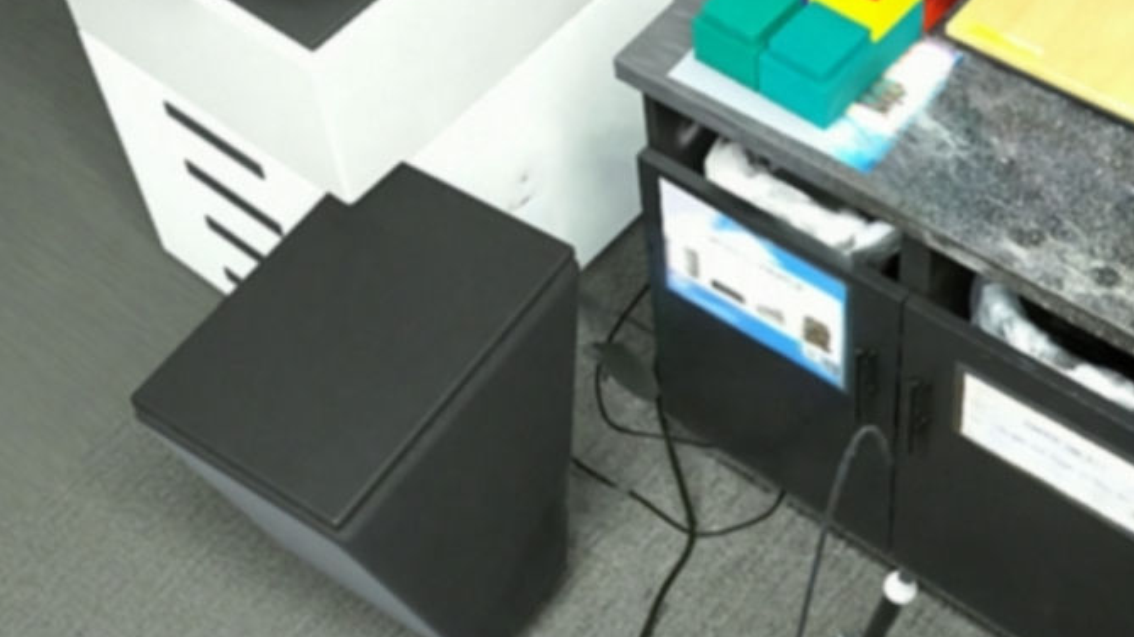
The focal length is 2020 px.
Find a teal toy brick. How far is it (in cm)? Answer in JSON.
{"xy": [831, 72], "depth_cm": 225.2}
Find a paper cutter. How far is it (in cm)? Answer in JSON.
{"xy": [1133, 43], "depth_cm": 226.0}
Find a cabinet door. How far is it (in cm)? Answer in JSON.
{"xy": [983, 519], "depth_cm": 254.6}
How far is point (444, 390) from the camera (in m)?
2.465
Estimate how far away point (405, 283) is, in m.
2.580
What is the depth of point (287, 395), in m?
2.487
